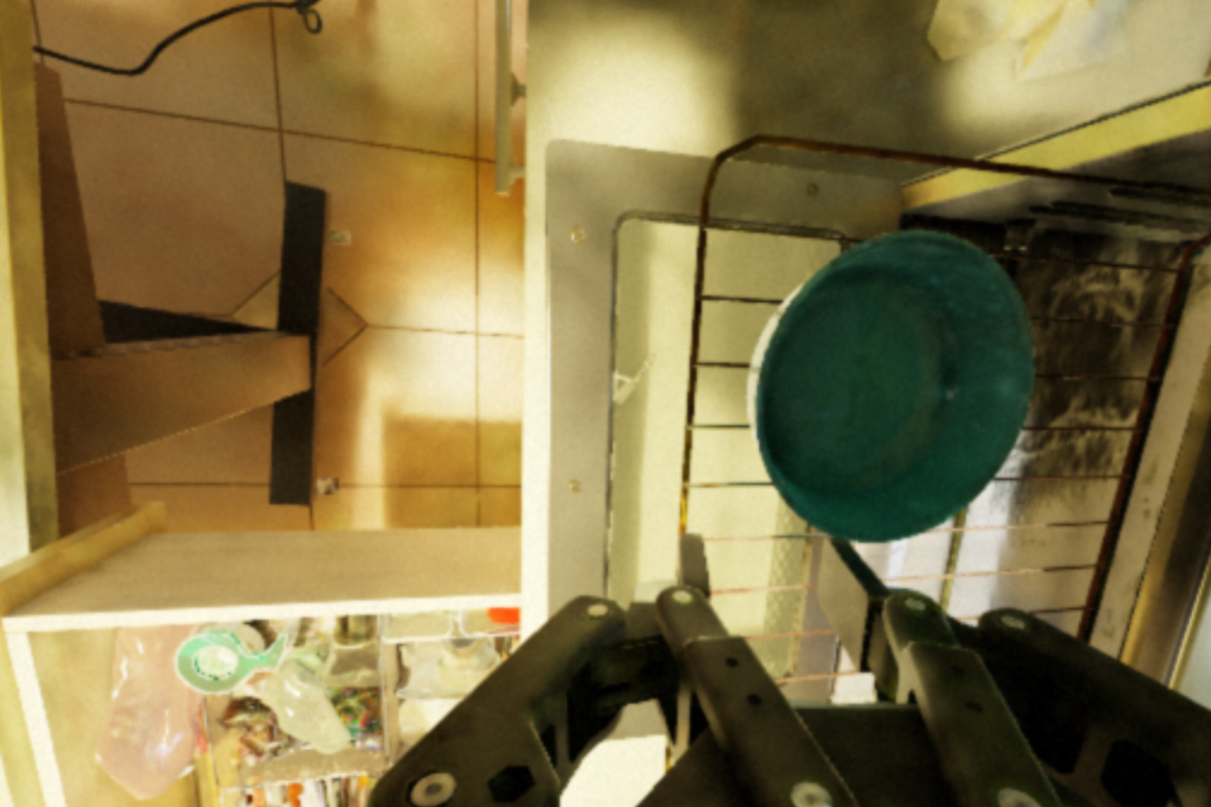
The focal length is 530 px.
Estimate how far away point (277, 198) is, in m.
1.051
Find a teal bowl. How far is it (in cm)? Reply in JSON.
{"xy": [880, 392], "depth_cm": 23.8}
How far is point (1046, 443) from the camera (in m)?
0.373
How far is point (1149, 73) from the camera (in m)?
0.396
